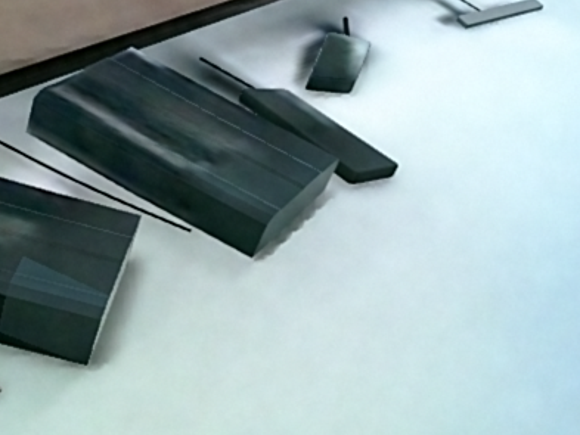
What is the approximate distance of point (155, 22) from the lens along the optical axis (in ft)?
3.219

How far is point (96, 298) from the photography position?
0.576 m

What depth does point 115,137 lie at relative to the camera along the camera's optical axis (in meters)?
0.739

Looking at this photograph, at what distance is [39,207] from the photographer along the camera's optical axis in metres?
0.625

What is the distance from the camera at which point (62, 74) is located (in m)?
0.861

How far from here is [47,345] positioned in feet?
1.925

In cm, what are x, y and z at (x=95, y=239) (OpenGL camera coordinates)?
(-13.8, -1.6, -61.7)

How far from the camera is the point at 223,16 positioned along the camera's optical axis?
1073mm

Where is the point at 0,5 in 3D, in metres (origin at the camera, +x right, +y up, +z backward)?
(-0.315, 0.232, -0.922)

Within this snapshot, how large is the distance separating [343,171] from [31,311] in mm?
396

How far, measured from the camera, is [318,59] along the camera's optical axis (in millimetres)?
1021

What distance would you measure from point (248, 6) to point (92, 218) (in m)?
0.561
